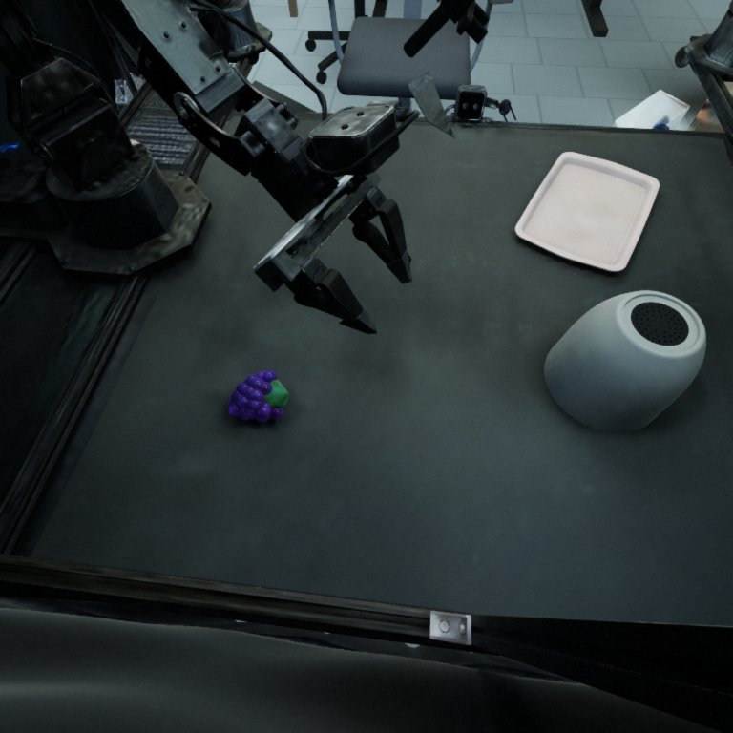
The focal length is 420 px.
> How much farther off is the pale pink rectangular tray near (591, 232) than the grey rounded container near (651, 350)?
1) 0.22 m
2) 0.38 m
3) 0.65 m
1) 0.22 m
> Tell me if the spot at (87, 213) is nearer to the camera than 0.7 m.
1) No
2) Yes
2) Yes
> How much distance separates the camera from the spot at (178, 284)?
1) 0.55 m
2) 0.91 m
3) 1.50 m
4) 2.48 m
1) 0.55 m
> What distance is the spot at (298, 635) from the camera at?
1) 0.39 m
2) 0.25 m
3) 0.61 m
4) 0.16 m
3) 0.61 m
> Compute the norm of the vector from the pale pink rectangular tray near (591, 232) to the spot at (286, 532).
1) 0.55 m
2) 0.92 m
1) 0.55 m
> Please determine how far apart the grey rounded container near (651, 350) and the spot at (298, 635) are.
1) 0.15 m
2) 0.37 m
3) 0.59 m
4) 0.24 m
3) 0.59 m
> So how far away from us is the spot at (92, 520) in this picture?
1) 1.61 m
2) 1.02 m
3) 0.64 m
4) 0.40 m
4) 0.40 m
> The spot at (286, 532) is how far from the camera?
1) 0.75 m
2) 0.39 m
2) 0.39 m
